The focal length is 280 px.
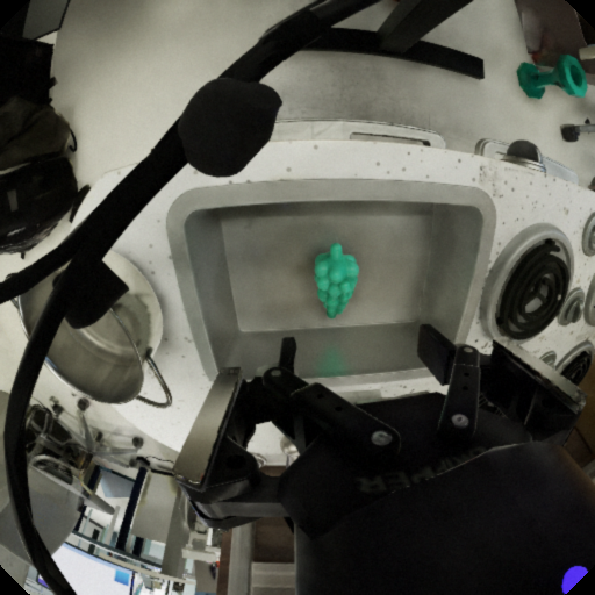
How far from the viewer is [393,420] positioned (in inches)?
3.17

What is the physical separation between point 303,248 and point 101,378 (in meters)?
0.23

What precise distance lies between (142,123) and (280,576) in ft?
3.19

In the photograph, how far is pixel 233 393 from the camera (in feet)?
0.31

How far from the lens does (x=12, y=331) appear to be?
36.86 inches

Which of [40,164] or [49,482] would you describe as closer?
[40,164]

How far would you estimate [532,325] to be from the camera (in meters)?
0.21

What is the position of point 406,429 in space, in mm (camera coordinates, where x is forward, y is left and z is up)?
(75, -34, -41)

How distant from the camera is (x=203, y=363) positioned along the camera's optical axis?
23.8 centimetres

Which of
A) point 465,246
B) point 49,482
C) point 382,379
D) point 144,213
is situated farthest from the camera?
point 49,482

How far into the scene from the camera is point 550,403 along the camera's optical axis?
65 millimetres

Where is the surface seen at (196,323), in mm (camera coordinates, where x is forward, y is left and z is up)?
(217, 83, -22)

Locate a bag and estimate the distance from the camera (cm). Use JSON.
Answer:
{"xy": [36, 141], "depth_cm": 39.4}

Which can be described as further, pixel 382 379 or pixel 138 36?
pixel 138 36

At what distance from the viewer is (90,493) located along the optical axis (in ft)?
2.99

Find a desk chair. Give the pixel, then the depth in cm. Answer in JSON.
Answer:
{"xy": [45, 472], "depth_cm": 80.8}

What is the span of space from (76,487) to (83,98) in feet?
5.50

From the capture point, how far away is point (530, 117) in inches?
21.22

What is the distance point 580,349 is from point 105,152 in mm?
1177
